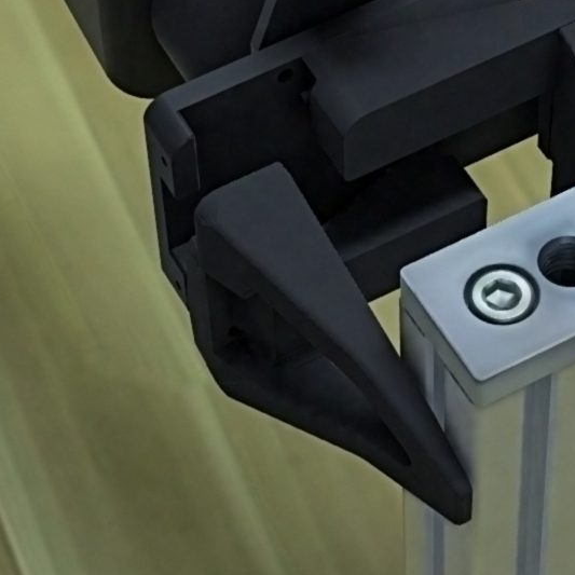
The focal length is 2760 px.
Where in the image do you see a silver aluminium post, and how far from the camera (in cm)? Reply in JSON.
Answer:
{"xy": [560, 377], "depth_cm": 53.5}

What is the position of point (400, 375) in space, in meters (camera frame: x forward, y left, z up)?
(0.553, -0.023, -0.018)

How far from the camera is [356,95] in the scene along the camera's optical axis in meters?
0.573

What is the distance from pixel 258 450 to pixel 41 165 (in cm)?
13.7

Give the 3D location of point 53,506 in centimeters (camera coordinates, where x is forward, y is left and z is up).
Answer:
(86.6, 7.3, -6.9)

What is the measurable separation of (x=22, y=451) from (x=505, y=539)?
0.330m

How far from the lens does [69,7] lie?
0.661 metres

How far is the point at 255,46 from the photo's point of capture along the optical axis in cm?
58.4

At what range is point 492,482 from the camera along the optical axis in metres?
0.553

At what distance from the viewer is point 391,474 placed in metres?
0.573

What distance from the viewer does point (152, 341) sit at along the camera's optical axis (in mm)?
900

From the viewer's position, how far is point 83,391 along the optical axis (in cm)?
89.0

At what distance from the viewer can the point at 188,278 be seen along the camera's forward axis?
0.594m
